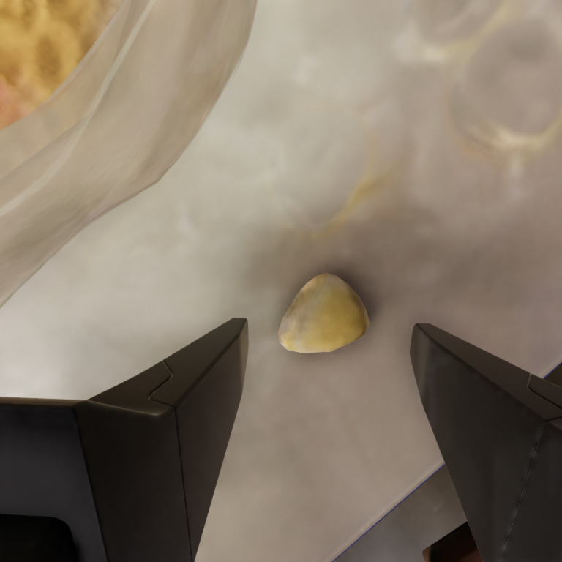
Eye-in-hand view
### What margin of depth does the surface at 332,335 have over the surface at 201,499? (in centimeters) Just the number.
4.3

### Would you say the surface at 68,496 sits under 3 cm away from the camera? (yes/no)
No.

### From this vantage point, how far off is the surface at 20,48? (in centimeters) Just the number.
10.6

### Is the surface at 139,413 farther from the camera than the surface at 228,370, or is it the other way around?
surface at 228,370

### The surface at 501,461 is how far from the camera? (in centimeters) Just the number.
6.9

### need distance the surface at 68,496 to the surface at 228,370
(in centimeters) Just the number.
4.8

